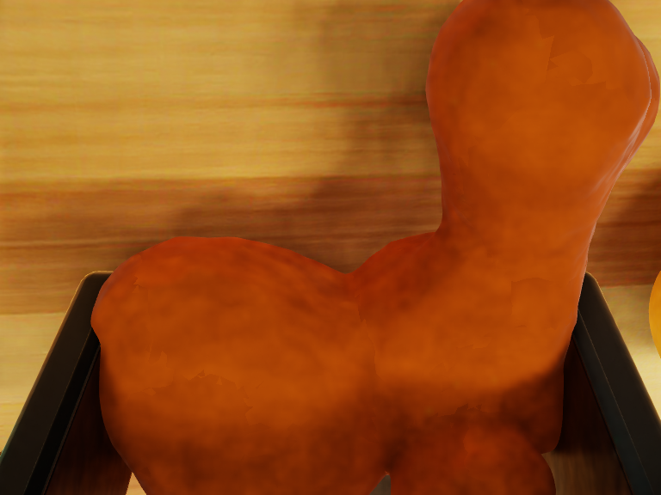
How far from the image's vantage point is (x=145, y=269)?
7.6 centimetres

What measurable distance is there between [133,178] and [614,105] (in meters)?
0.07

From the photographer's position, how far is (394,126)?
0.10 metres

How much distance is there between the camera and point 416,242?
85mm

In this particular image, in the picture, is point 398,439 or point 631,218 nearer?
point 398,439

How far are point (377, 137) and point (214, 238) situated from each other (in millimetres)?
32

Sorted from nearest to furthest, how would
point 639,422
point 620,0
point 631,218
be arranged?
point 639,422 → point 620,0 → point 631,218

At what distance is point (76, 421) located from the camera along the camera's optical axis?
0.07 meters

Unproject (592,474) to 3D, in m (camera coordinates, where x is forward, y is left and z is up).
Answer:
(0.068, -0.027, -0.024)

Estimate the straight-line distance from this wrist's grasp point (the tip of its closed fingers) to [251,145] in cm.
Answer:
2.7

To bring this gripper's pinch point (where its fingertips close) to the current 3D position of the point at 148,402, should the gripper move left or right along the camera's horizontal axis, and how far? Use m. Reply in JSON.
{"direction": "left", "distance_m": 0.022}

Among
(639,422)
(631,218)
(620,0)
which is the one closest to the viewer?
(639,422)

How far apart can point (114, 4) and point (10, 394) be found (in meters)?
0.09

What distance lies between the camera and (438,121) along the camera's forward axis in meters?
0.06

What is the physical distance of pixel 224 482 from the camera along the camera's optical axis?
0.236 feet

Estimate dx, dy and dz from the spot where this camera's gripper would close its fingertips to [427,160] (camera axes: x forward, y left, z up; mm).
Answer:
(9, -13, 21)

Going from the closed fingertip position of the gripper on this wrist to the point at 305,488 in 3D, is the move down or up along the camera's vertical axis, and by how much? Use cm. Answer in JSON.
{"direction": "down", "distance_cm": 2.0}

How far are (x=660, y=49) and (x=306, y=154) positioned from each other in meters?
0.05

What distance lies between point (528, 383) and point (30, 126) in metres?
0.07

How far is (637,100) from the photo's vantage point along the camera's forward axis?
0.187ft

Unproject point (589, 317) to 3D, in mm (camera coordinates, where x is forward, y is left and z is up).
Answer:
(76, -30, -8)

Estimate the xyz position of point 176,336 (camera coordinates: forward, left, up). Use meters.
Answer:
(0.071, 0.017, -0.010)

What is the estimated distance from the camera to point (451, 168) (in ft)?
0.21

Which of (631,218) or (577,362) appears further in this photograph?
(631,218)

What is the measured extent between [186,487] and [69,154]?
5.1cm

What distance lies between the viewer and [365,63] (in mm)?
90

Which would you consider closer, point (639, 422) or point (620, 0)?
point (639, 422)
